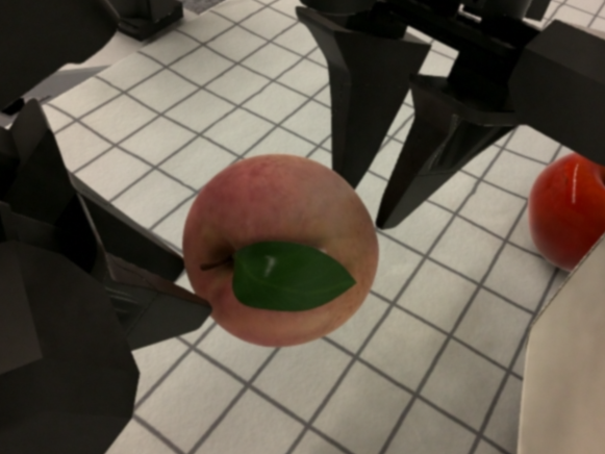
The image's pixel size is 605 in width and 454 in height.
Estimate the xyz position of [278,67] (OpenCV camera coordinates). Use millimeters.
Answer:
(-21, -143, 523)

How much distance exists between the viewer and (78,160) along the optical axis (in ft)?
1.40

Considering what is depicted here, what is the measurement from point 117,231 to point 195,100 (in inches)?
11.54

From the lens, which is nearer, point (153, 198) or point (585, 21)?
point (153, 198)

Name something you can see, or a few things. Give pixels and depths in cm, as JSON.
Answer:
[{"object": "pink peach", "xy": [306, 225], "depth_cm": 20.2}]

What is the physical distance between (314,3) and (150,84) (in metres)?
0.36

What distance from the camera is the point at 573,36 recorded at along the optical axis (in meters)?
0.15

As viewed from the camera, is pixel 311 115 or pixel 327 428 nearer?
pixel 327 428

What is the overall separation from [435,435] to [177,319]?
173 mm

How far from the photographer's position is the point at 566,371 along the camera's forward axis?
0.24m

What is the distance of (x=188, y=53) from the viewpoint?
52.3 centimetres

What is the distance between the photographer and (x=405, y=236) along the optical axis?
0.40 m

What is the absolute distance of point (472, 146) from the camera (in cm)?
22.3

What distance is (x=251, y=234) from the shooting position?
203 millimetres

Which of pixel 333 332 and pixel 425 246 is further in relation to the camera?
pixel 425 246

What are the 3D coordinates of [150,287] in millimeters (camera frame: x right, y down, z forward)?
(-46, 19, 181)

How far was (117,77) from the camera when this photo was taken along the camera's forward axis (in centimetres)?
49.1

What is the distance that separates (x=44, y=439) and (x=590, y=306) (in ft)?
0.70
